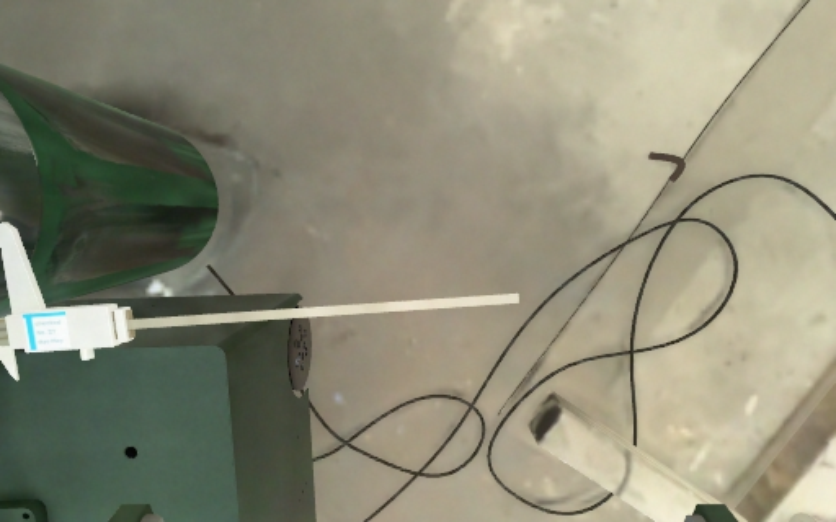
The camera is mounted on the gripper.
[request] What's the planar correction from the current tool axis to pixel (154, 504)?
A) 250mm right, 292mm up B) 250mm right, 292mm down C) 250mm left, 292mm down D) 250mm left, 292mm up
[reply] C
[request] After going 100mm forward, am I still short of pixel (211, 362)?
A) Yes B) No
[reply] A
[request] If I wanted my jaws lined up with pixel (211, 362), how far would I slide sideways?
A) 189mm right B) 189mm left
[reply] B
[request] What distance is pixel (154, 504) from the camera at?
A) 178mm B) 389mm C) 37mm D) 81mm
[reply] B
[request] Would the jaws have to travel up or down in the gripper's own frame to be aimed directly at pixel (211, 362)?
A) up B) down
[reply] B
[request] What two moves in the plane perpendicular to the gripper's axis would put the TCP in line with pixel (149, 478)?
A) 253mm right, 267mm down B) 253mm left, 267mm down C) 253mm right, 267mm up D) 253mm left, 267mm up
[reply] B
